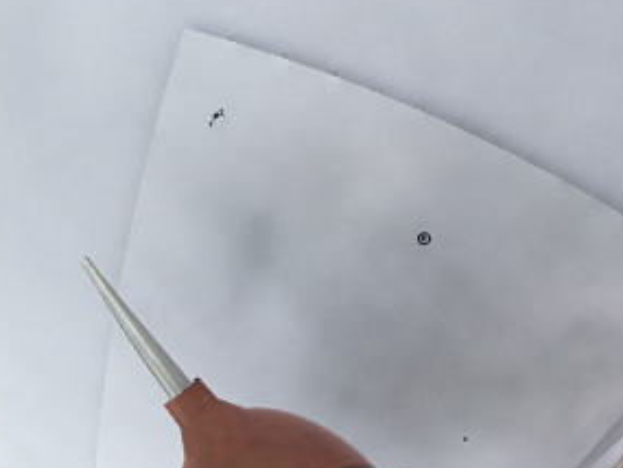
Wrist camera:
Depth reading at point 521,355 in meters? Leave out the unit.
0.168

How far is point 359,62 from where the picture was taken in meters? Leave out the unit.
0.141

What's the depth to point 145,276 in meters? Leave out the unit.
0.178

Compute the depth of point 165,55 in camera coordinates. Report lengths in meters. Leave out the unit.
0.148

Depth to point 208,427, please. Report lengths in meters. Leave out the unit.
0.126

